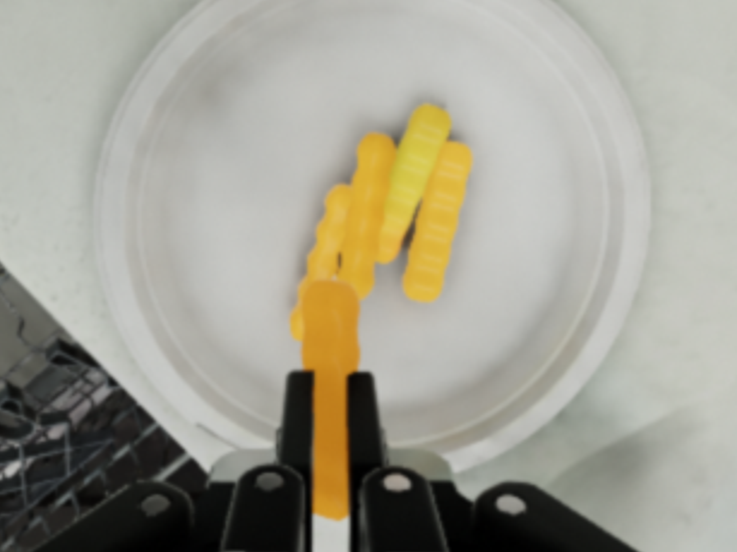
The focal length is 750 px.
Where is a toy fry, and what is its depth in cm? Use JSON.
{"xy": [430, 214], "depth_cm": 24.4}
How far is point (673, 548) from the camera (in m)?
0.28
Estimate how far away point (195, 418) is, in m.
0.25
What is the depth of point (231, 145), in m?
0.25
